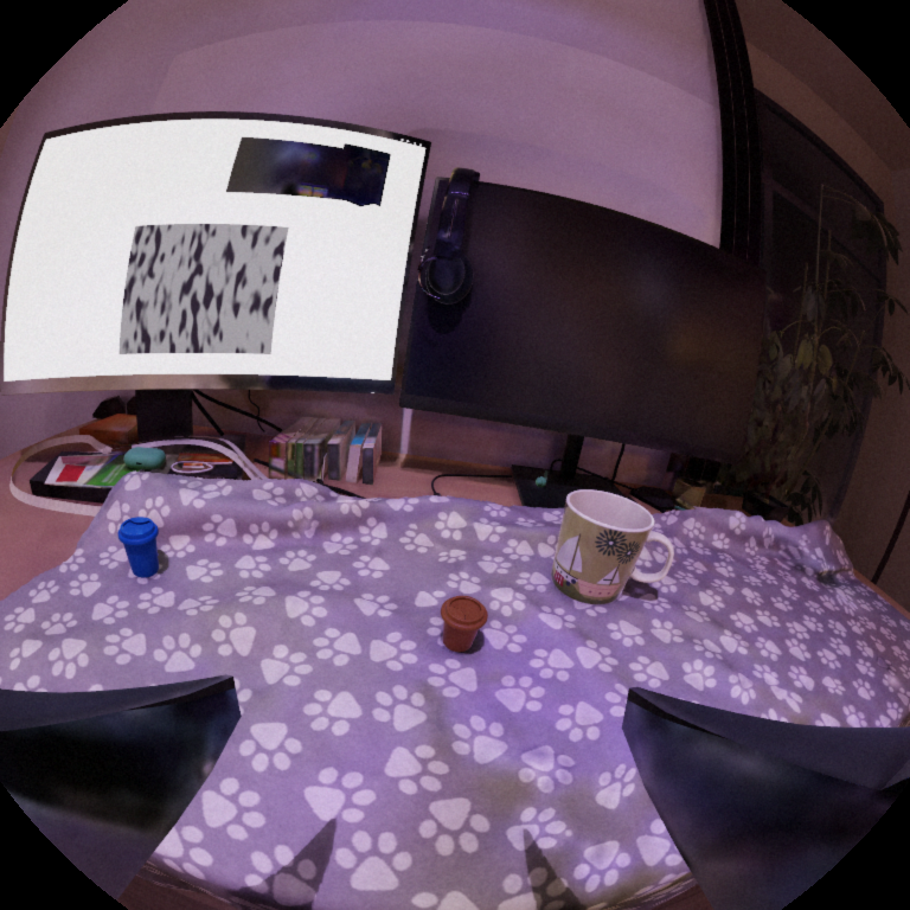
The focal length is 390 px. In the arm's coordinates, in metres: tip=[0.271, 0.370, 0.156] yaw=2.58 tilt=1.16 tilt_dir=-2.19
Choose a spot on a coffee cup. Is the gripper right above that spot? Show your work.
Coffee cup: at (581, 559)
Spot straight below the gripper: (394, 862)
Offset right in the picture ≈ 0.134 m
Offset up in the picture ≈ 0.236 m
Picture right, in the arm's axes = (cos(yaw), sin(yaw)) = (cos(2.58), sin(2.58)) = (-0.846, 0.533)
Picture up, in the arm's axes = (-sin(yaw), cos(yaw)) = (-0.533, -0.846)
Move = offset right × picture right + offset up × picture up = 0.134 × (-0.846, 0.533) + 0.236 × (-0.533, -0.846) = (-0.239, -0.128) m
Target = tip + move = (0.271, 0.370) + (-0.239, -0.128) = (0.032, 0.242) m
Length of the move = √((-0.239)² + (-0.128)²) = 0.271 m
Lined up (within 0.02 m)? 0.271 ≥ 0.02, so no
